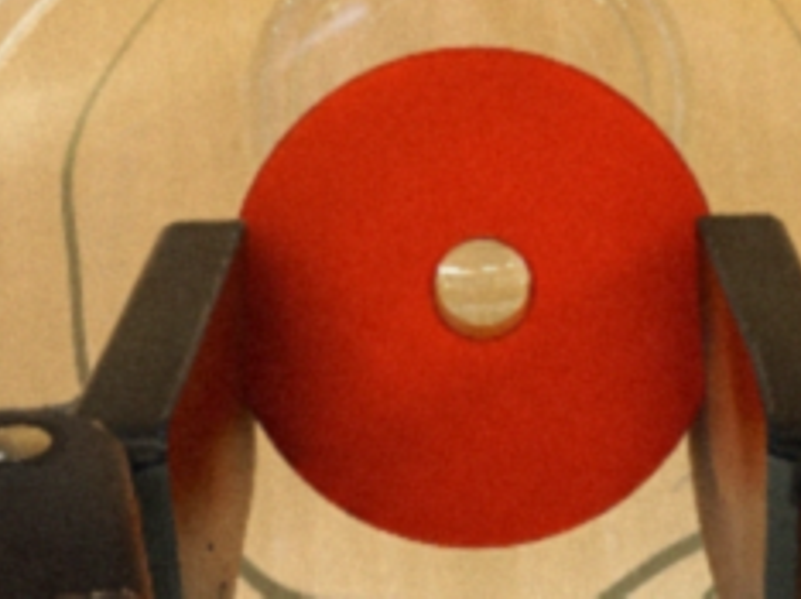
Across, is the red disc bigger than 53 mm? no
